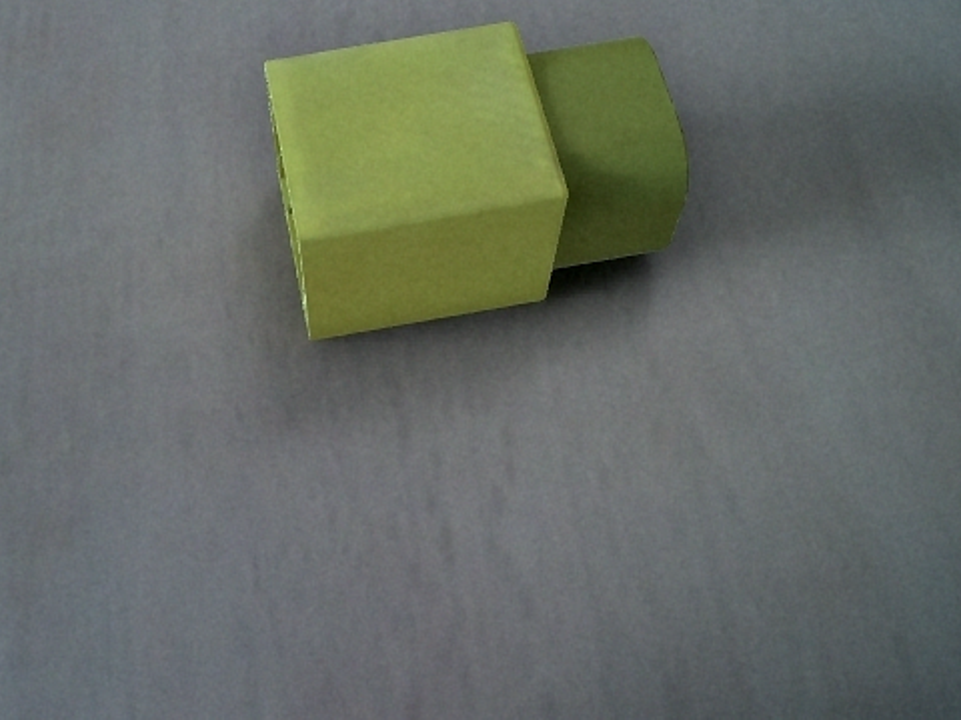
A gripper closing on the yellow-green hollow block needs an opening of about 5.6 cm.
In camera coordinates, the yellow-green hollow block has a depth of 18.3 cm.
